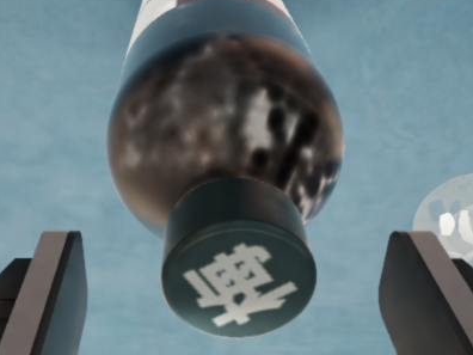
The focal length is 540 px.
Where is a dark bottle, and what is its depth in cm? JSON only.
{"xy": [231, 26], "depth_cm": 14.0}
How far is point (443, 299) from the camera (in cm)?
8.9
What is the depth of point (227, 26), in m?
0.14
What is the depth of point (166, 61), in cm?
13.2
